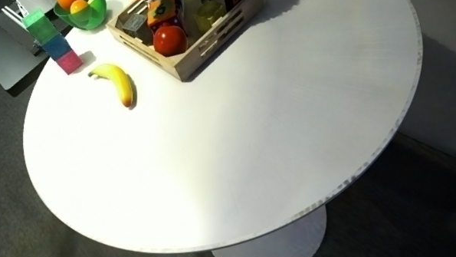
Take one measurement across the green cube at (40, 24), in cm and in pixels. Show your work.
Physical size ≈ 5.4 cm
Edges: (30, 33), (49, 19)
Size in pixels = √((49 − 30)² + (33 − 19)²) = 24 px
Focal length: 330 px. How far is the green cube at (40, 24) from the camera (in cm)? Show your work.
Depth = focal length × physical size ÷ size in pixels = 330 × 5.4 ÷ 24 = 74.3 cm
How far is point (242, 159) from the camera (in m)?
0.57
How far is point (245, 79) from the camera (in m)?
0.67
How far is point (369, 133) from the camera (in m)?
0.52
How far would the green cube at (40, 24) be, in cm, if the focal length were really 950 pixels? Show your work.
Depth = focal length × physical size ÷ size in pixels = 950 × 5.4 ÷ 24 = 213.8 cm
